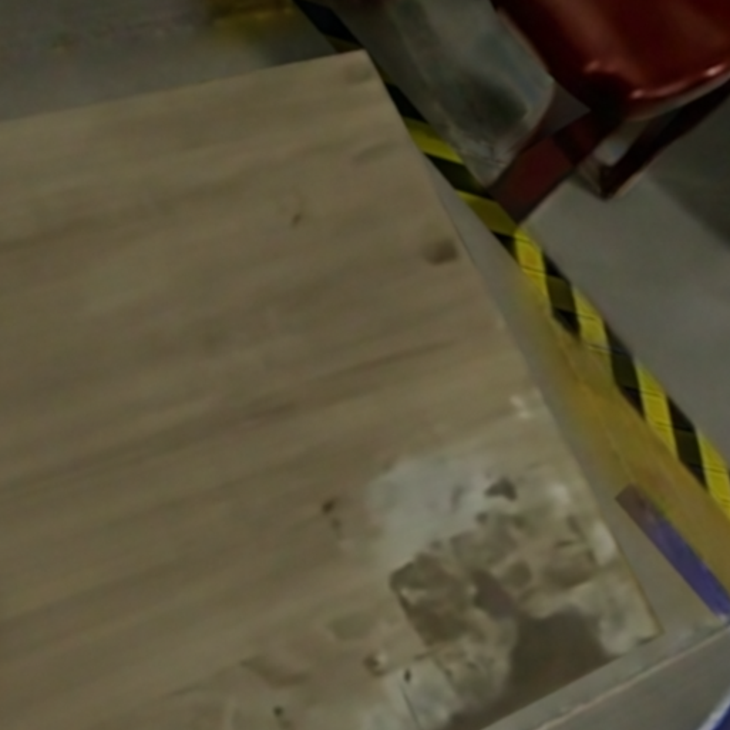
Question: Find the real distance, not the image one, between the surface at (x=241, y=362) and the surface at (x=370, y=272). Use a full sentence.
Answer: distance from the surface at (x=241, y=362) to the surface at (x=370, y=272) is roughly 15.1 cm

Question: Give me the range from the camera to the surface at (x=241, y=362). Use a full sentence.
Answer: The distance between the camera and the surface at (x=241, y=362) comes out to 107.7 cm.

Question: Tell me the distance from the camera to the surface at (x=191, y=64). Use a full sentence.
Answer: The surface at (x=191, y=64) has a depth from the camera of 209.8 cm.

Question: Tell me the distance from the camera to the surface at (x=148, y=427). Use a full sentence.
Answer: The distance from the camera to the surface at (x=148, y=427) is 102.6 cm.

